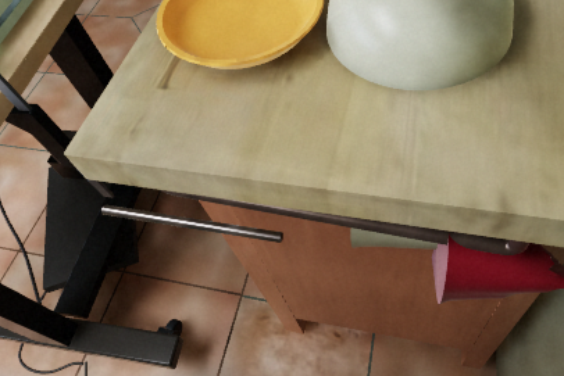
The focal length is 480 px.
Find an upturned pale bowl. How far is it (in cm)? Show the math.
Location: (409, 0)
Opposite edges: (327, 13), (513, 13)
Size in pixels = 513 - 327 = 186 px
Actual size ≈ 17.4 cm
Depth = focal length × actual size / size in pixels = 480 × 17.4 / 186 = 44.9 cm
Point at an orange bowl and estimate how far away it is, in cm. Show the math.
Location: (210, 9)
Opposite edges: (158, 12), (321, 12)
Size in pixels = 321 - 158 = 163 px
Actual size ≈ 18.0 cm
Depth = focal length × actual size / size in pixels = 480 × 18.0 / 163 = 53.0 cm
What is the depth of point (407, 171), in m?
0.399
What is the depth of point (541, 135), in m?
0.404
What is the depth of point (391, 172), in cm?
40.0
